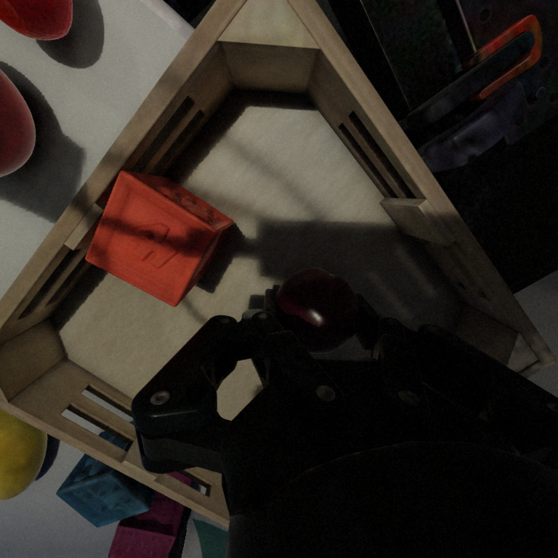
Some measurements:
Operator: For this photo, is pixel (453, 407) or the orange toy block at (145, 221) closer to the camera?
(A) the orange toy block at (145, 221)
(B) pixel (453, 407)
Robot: (B)
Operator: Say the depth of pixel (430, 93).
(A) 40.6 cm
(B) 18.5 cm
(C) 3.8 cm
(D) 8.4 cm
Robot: (B)
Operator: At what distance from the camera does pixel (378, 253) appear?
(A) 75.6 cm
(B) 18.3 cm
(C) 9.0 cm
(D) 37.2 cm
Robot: (B)
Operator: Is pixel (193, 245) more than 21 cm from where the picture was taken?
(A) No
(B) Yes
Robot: (A)
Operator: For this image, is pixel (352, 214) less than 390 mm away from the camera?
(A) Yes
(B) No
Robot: (A)
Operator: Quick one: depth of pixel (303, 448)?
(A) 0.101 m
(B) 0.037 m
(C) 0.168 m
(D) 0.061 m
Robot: (D)
